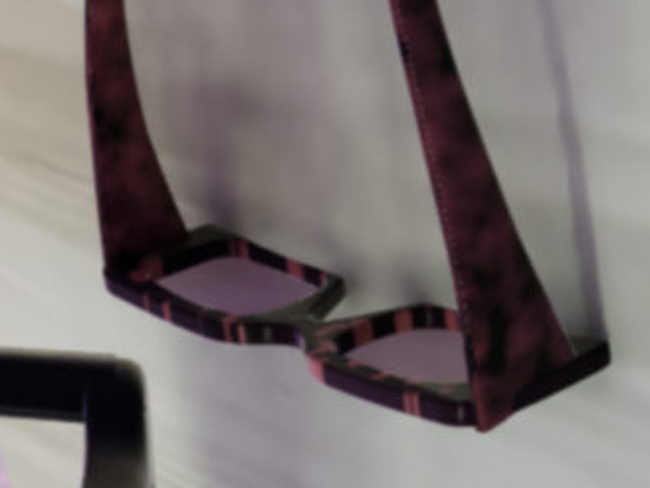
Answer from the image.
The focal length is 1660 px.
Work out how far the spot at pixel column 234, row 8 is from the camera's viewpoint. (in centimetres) Roughly 40.0 cm.
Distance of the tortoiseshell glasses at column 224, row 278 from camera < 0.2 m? No.
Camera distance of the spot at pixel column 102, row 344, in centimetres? Roughly 52.8 cm from the viewpoint.
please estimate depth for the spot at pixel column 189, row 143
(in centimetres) 43.9 cm, roughly.
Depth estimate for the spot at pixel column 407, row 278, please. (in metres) 0.383 m from the camera.
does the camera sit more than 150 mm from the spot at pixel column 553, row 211 Yes.
